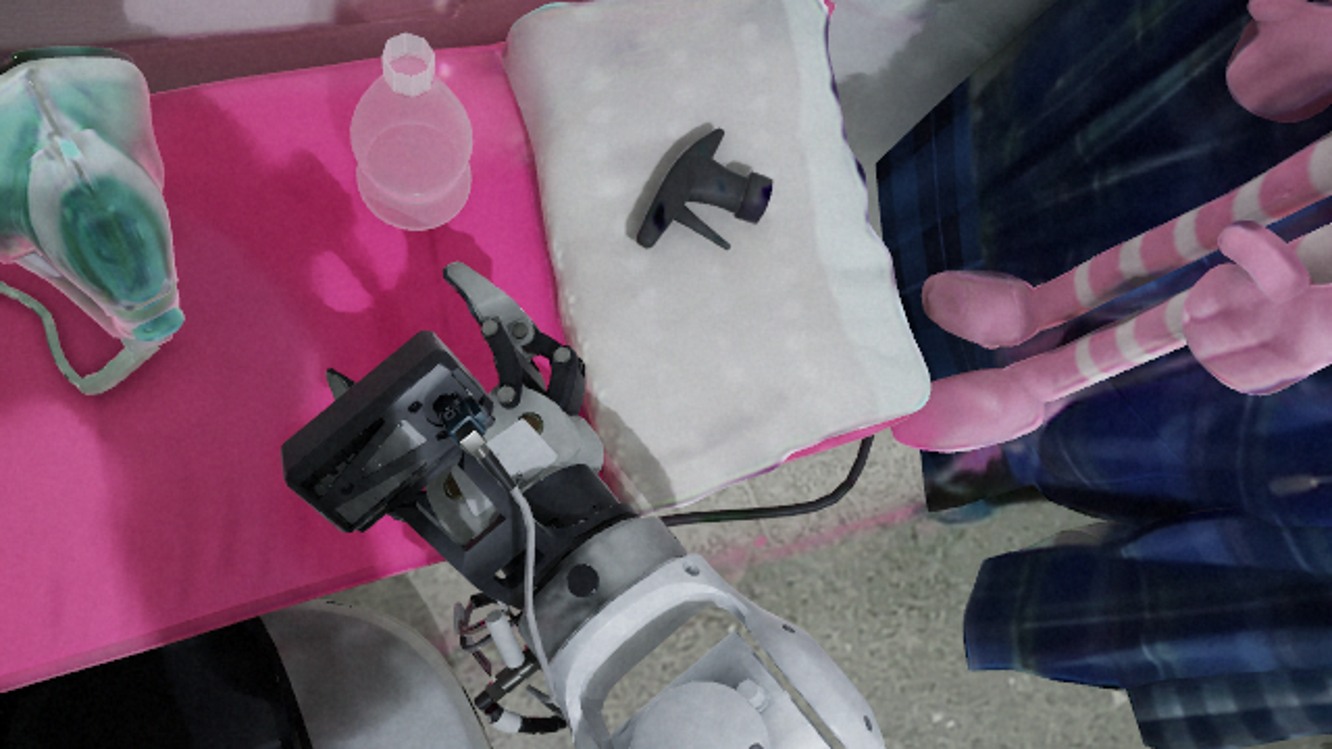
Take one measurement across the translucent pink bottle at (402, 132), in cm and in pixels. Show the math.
True span ≈ 6.5 cm
Opposite edges: (349, 132), (472, 132)
Apparent span = 472 - 349 = 123 px
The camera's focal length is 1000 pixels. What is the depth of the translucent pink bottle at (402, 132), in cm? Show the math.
Depth = focal length × true span / apparent span = 1000 × 6.5 / 123 = 52.8 cm
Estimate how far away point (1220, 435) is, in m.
0.62
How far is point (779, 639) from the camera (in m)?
0.37
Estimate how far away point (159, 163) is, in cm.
45.8
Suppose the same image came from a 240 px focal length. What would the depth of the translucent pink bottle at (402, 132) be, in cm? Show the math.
Depth = focal length × true span / apparent span = 240 × 6.5 / 123 = 12.7 cm
